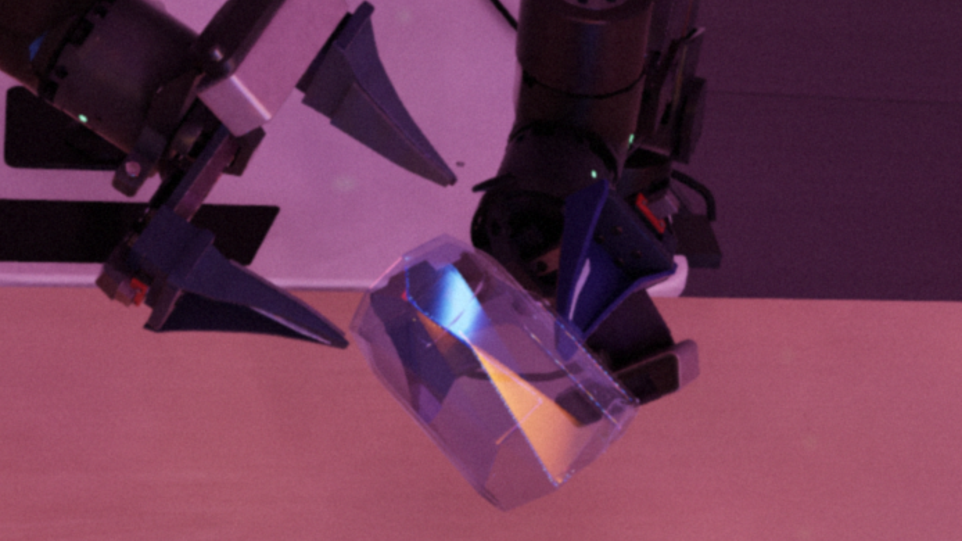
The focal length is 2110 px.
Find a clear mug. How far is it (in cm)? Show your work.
Pixel: (423, 344)
Opposite edges: (390, 266), (579, 470)
Apparent size = sqrt((579 - 390)^2 + (470 - 266)^2) = 278 px
True size: about 12.1 cm
Distance = focal length * true size / apparent size = 2110 * 12.1 / 278 = 91.8 cm
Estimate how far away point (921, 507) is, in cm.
113.9
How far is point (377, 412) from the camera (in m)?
1.122
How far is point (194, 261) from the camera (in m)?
0.823
